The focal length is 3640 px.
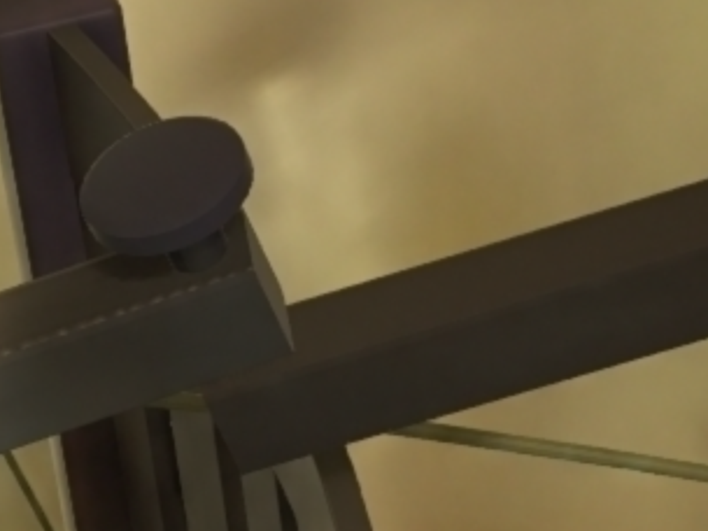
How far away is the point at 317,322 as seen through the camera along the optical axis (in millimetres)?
731

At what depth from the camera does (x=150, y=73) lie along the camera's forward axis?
1.282 metres

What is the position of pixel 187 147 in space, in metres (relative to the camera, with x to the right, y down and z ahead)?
(-0.032, -0.023, 0.703)

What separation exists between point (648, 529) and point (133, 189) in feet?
2.781

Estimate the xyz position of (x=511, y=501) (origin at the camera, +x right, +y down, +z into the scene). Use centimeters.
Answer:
(6.4, 9.6, 147.3)

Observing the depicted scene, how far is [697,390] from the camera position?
1.495m

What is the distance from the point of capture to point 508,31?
4.438 ft

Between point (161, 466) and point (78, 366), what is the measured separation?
10.82 inches

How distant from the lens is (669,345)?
2.389ft

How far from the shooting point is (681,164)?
1429 mm

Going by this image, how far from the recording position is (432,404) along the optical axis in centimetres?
73.4

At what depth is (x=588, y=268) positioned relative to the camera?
0.717 m

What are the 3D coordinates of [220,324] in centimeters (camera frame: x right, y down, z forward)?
(-2.6, 1.2, 71.5)

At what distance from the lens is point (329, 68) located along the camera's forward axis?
4.330 ft
